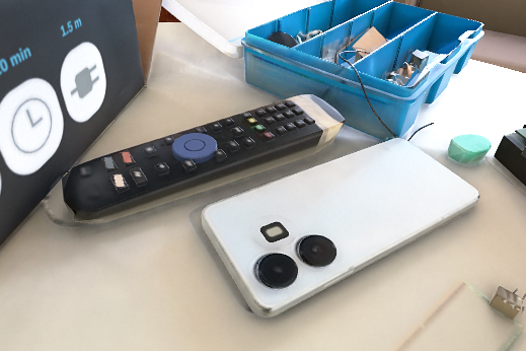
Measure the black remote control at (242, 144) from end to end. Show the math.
Real size: about 18.2 cm
Opposite edges: (64, 201), (340, 114)
Size in pixels = sqrt((340 - 64)^2 + (201 - 114)^2) = 289 px
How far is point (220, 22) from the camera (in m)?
0.39
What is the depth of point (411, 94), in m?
0.28
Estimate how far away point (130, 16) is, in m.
0.30
